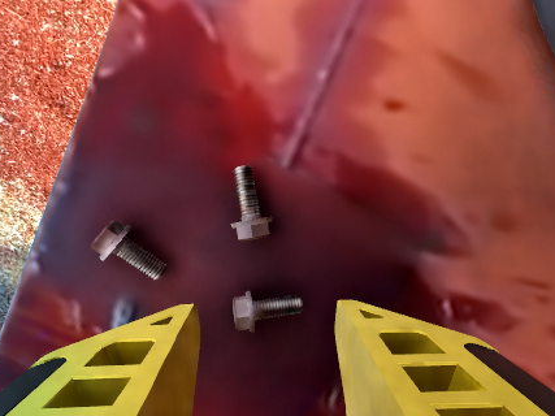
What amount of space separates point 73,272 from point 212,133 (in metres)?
0.064

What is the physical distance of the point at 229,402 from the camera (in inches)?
4.28

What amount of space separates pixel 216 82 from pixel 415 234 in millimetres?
78

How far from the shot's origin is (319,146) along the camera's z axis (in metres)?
0.094

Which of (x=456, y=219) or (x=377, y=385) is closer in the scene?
(x=377, y=385)

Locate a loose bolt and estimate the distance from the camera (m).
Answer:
(252, 310), 0.090 m

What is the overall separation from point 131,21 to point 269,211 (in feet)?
0.221

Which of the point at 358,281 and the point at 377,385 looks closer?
the point at 377,385

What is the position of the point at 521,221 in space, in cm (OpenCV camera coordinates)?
(7.8, 0.4, 10.0)

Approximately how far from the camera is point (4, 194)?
0.849 meters

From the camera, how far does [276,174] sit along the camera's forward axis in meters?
0.095

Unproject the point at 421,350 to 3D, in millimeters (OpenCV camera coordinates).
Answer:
(33, 32, 70)

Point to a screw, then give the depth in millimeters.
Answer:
(104, 246), 86 millimeters

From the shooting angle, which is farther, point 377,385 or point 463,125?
point 463,125

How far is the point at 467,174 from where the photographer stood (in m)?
0.096

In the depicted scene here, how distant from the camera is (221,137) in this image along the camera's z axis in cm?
9.2

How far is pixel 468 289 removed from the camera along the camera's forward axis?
10.3cm

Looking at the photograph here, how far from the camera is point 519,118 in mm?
94
